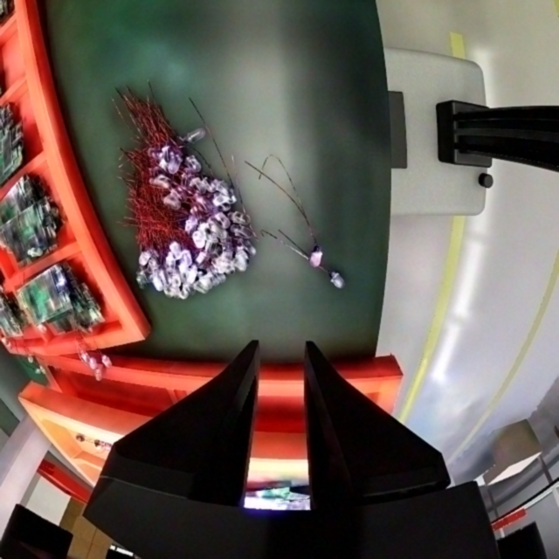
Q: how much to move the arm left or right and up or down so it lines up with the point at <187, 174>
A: Move the gripper 5.9 cm left and 6.7 cm up.
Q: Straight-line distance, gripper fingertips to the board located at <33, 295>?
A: That's about 22.9 cm.
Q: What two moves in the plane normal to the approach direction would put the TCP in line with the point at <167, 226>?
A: 7.6 cm left and 3.4 cm up, then it's aligned.
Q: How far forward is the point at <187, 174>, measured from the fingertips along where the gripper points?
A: 7.3 cm from the fingertips.
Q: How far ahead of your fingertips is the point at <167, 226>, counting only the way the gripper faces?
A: About 7.2 cm along the axis.
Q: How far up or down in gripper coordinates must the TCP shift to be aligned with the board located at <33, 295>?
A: The TCP, moving up or down in the gripper frame to center on the board located at <33, 295>, needs to go 1.3 cm down.
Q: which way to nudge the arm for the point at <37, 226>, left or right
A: Should be left.
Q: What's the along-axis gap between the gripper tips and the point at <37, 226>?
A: That'd be 6.2 cm.
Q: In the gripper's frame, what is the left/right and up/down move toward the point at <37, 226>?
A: In the gripper frame, pointing the fingers straight at the point at <37, 226> calls for a shift of 19.4 cm left and 4.6 cm up.
